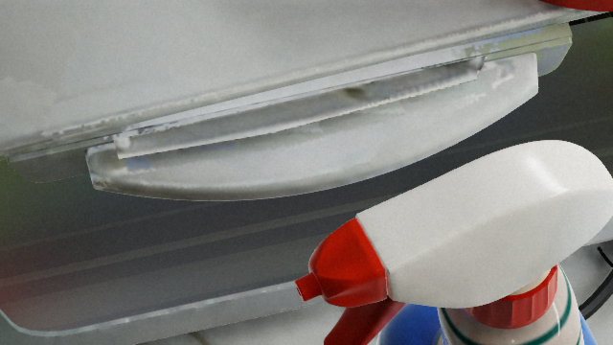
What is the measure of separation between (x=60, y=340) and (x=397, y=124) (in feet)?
0.666

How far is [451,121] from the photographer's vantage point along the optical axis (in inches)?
24.16

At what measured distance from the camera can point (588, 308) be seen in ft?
2.516

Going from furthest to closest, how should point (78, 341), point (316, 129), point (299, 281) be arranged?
1. point (78, 341)
2. point (316, 129)
3. point (299, 281)

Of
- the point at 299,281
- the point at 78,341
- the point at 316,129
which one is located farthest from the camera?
the point at 78,341

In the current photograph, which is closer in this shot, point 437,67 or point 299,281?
point 299,281

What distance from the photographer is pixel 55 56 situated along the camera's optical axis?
2.059 feet

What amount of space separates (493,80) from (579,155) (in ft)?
0.298

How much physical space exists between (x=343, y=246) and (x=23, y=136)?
147 millimetres

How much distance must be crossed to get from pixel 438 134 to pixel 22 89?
0.137m

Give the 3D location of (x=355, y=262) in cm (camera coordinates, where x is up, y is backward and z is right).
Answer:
(-2.4, -50.9, 1.3)

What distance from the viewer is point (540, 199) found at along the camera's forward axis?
0.516m

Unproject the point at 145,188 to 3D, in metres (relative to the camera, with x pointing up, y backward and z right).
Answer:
(-0.005, -0.611, -0.052)

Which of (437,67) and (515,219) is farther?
(437,67)

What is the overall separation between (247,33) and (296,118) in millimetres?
36

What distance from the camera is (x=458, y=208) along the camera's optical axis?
513mm

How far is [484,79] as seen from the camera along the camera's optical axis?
62.0cm

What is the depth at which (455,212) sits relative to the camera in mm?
513

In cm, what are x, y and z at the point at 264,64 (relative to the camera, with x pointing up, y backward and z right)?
(3.5, -62.1, -1.4)

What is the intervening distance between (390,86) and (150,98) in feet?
0.256

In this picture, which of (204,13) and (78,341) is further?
(78,341)

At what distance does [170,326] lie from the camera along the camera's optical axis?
2.492ft

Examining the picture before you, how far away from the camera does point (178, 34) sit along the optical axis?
0.628 metres
